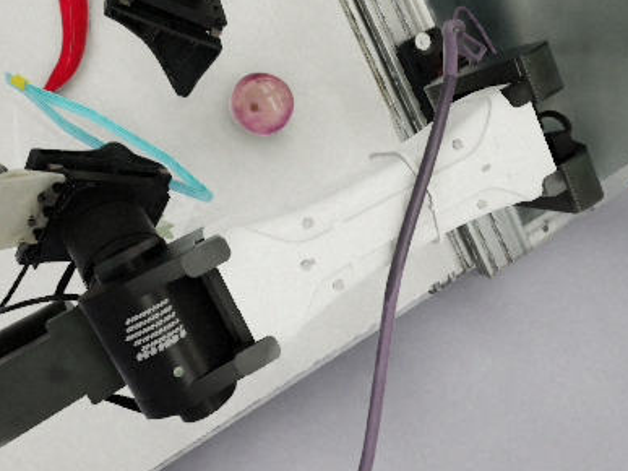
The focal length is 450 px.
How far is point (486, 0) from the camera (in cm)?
70.1
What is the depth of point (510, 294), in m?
0.660
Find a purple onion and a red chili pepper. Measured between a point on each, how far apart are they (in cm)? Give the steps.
Purple onion: at (255, 91), depth: about 55.5 cm
Red chili pepper: at (77, 10), depth: about 53.0 cm
Difference across the image: about 22.7 cm
Depth difference = 55.5 - 53.0 = 2.5 cm
Total distance = sqrt(difference across the image^2 + depth difference^2) = sqrt(22.7^2 + 2.5^2) = 22.8 cm
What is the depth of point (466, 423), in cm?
48.0
